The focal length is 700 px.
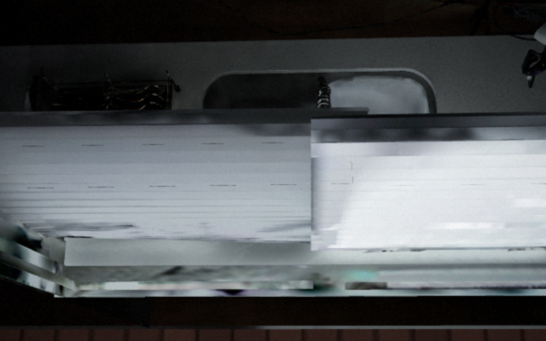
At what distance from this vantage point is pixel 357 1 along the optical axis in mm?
3156

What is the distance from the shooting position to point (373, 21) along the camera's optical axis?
312.2 cm

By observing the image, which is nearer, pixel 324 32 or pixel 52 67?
pixel 52 67

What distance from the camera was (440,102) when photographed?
2.027m

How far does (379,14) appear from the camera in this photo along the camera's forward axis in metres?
3.130

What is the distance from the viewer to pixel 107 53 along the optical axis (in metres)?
2.128

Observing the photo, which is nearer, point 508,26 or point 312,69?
point 312,69

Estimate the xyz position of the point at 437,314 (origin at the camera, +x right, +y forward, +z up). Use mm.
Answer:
(641, 2743, -564)

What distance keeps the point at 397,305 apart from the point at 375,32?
3.910 feet

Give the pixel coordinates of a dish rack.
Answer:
[68,101]

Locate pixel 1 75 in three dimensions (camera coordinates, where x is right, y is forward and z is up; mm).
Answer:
(-822, 2125, 288)

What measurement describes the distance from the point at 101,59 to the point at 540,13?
1242 millimetres

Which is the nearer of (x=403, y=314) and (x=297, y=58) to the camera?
(x=297, y=58)

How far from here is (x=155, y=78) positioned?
2096 mm

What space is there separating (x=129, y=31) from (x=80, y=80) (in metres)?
1.127

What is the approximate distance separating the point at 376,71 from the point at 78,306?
1562 mm

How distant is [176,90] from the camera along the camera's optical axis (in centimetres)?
206.6

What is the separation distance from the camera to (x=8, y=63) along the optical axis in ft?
7.008
